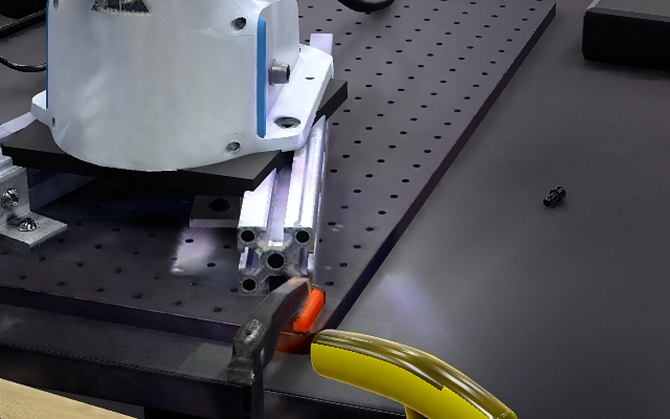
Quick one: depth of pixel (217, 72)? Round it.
Around 110 centimetres.
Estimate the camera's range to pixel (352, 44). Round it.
Around 144 centimetres.
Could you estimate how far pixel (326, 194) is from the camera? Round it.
Around 119 centimetres.
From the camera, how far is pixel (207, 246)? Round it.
Around 113 centimetres.
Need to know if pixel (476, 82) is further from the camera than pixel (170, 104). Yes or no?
Yes.
